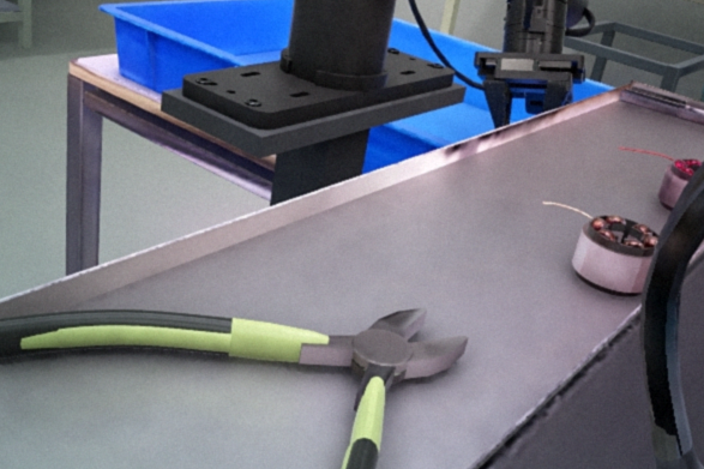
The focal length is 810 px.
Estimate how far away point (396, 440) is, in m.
0.245
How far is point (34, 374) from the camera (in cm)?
24.6
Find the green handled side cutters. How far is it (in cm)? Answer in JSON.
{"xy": [378, 365], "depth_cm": 26.1}
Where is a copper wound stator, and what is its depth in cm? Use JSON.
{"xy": [609, 265], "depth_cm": 34.8}
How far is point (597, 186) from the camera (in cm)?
47.6
